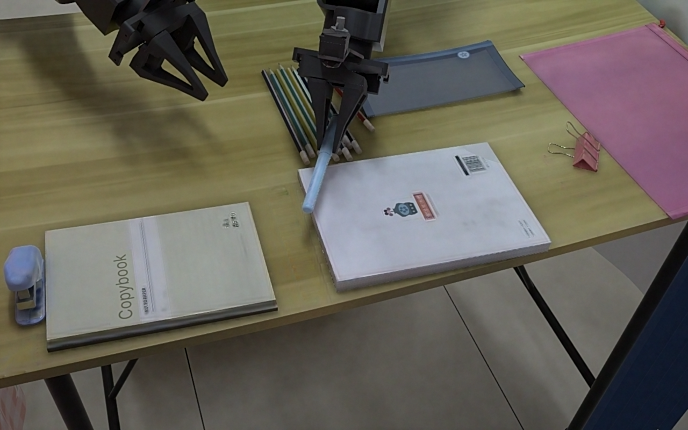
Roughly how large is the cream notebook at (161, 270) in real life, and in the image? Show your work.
Actual size ≈ 21.1 cm
Endpoints: (46, 292), (262, 252)
Size in the image = sqrt((262 - 46)^2 + (292 - 252)^2) = 220 px
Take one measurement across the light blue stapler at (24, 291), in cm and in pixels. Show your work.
Actual size ≈ 7.5 cm
Endpoints: (23, 246), (25, 326)
Size in the image = sqrt((25 - 23)^2 + (326 - 246)^2) = 80 px
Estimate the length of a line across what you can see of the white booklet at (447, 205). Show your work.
Actual size ≈ 24.0 cm
Endpoints: (316, 231), (519, 192)
Size in the image = sqrt((519 - 316)^2 + (231 - 192)^2) = 207 px
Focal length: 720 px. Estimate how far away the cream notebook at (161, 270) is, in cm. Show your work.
Distance = focal length * actual size / size in the image = 720 * 21.1 / 220 = 69.1 cm
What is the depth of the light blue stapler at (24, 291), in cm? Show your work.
Distance = focal length * actual size / size in the image = 720 * 7.5 / 80 = 67.5 cm
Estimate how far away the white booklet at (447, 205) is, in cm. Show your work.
Distance = focal length * actual size / size in the image = 720 * 24.0 / 207 = 83.5 cm
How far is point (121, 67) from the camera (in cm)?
96.0
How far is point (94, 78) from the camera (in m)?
0.939
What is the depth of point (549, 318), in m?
1.390
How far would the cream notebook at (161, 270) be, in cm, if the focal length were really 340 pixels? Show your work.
Distance = focal length * actual size / size in the image = 340 * 21.1 / 220 = 32.6 cm
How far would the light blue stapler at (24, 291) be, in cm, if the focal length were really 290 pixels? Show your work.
Distance = focal length * actual size / size in the image = 290 * 7.5 / 80 = 27.2 cm
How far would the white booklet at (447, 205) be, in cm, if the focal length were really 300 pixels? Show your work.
Distance = focal length * actual size / size in the image = 300 * 24.0 / 207 = 34.8 cm
